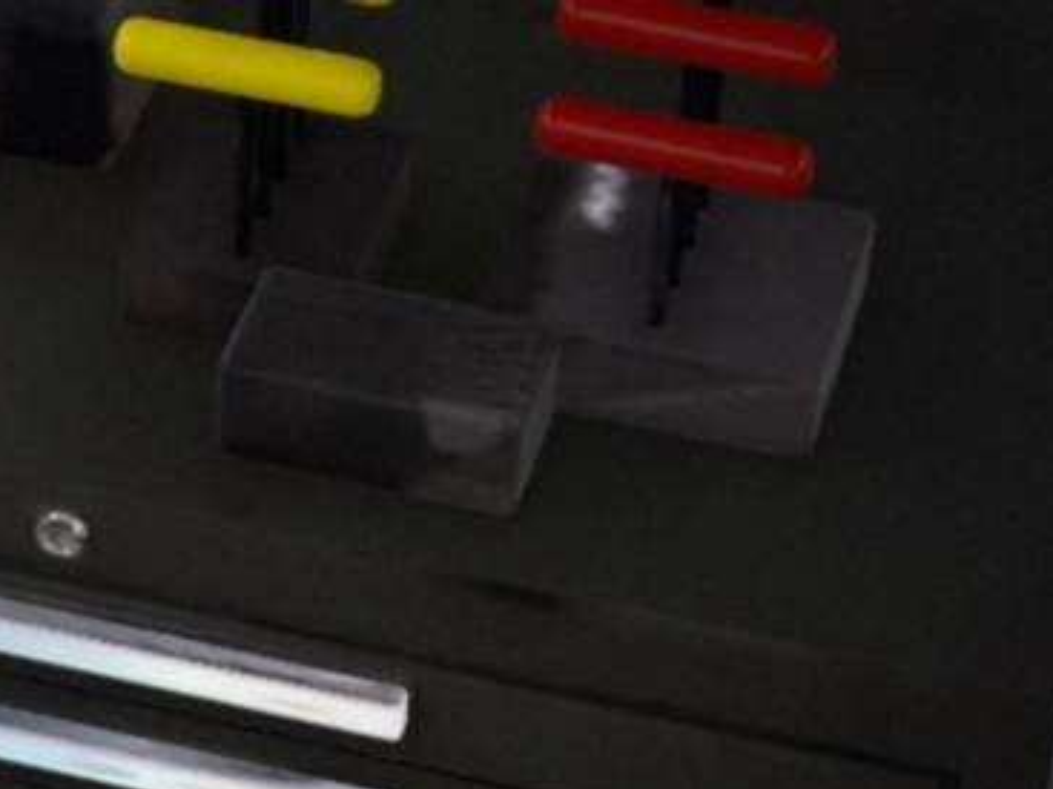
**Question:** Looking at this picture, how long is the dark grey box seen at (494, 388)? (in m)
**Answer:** 0.11 m.

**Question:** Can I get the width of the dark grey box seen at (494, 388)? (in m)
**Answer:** 0.07 m.

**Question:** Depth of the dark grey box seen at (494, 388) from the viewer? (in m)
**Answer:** 1.61 m.

